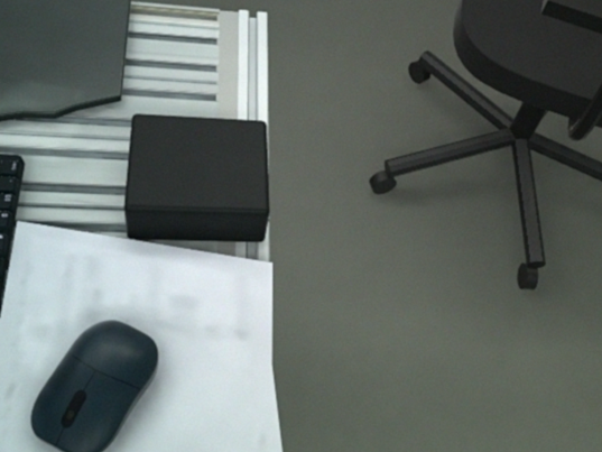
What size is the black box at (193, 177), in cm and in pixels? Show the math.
True size ≈ 11.9 cm
Edge pixels: (126, 176), (268, 180)
Size in the image = √((268 - 126)² + (180 - 176)²) = 142 px
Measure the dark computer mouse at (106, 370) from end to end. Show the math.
True size ≈ 9.9 cm
Edge pixels: (56, 448), (134, 327)
Size in the image = √((134 - 56)² + (448 - 327)²) = 144 px
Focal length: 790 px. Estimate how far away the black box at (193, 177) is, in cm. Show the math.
Depth = focal length · true size / size in the image = 790 · 11.9 / 142 = 66.2 cm
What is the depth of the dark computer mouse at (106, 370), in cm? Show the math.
Depth = focal length · true size / size in the image = 790 · 9.9 / 144 = 54.3 cm
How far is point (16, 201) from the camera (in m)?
0.671
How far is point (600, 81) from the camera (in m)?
1.327
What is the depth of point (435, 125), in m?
1.861
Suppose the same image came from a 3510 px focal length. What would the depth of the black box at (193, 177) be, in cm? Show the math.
Depth = focal length · true size / size in the image = 3510 · 11.9 / 142 = 294.1 cm
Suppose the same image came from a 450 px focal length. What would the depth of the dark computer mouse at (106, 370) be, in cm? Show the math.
Depth = focal length · true size / size in the image = 450 · 9.9 / 144 = 30.9 cm
